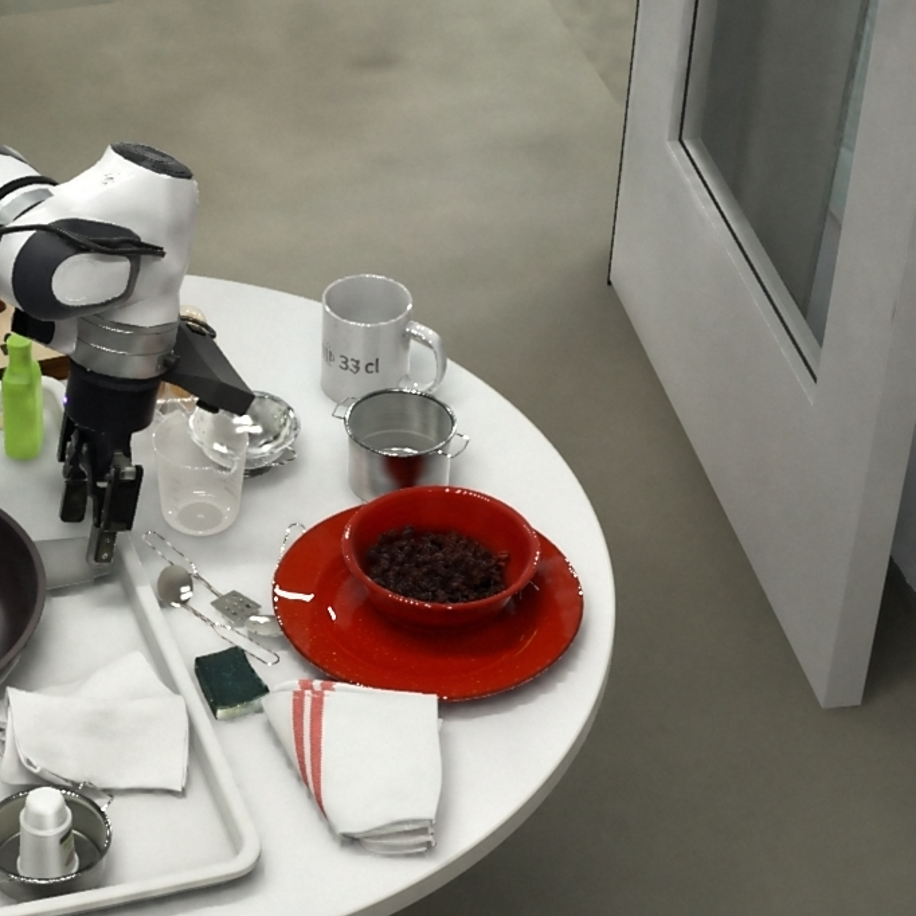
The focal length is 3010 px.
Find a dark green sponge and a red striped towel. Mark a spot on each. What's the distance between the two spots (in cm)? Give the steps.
Dark green sponge: at (215, 673), depth ≈ 243.3 cm
Red striped towel: at (384, 768), depth ≈ 231.3 cm
Offset across the image ≈ 14.7 cm
Depth offset = 243.3 − 231.3 = 12.0 cm
Straight-line distance = √(offset across the image² + depth offset²) = √(14.7² + 12.0²) = 19.0 cm
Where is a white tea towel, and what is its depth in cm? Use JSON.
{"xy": [113, 715], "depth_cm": 234.0}
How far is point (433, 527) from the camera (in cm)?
256.1
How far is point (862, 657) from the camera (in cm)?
345.7
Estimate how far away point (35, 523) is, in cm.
259.7
